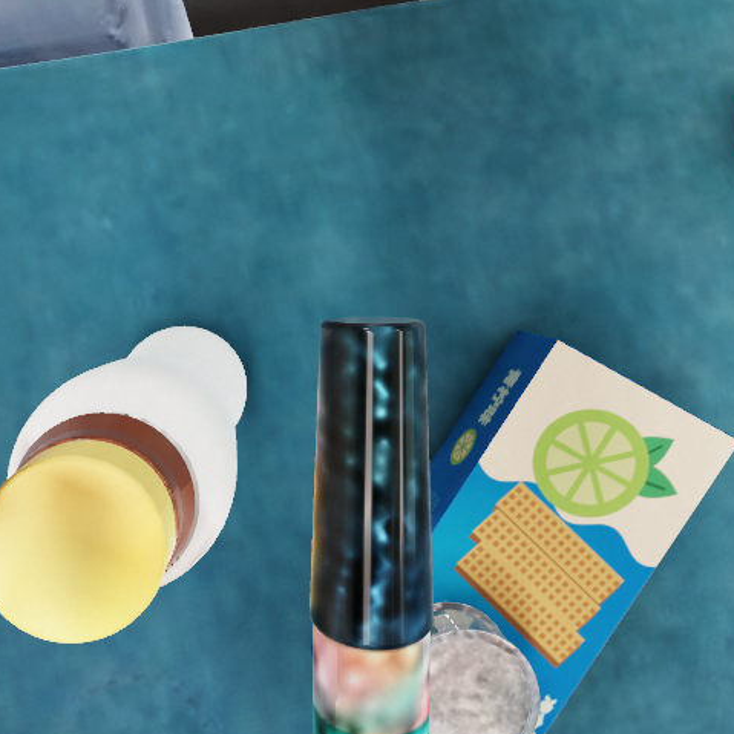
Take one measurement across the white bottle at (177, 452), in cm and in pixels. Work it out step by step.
Actual span ≈ 5.4 cm
Edges: (74, 378), (234, 493)
Span in pixels = √((234 - 74)² + (493 - 378)²) = 197 px
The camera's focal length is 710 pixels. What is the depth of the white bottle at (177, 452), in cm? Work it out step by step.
Depth = focal length × actual span / span in pixels = 710 × 5.4 / 197 = 19.5 cm
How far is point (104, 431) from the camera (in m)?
0.170
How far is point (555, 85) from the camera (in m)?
0.362
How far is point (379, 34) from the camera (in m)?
0.358
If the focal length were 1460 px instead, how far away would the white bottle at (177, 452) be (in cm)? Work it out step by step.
Depth = focal length × actual span / span in pixels = 1460 × 5.4 / 197 = 40.0 cm
